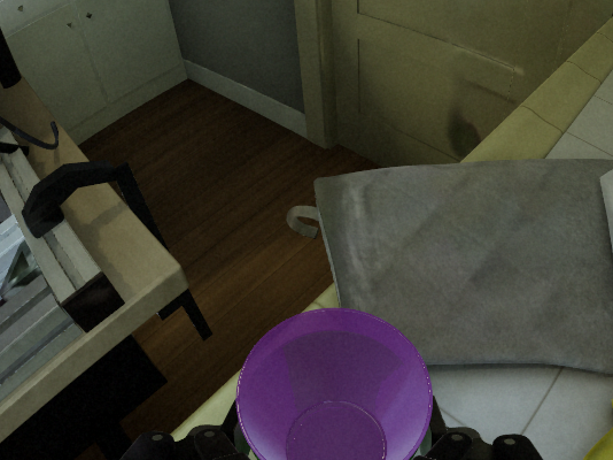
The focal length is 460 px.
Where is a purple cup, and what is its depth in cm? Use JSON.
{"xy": [346, 366], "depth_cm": 22.4}
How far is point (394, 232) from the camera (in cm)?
30.0
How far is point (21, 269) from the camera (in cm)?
29.0
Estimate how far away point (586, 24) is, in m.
0.850
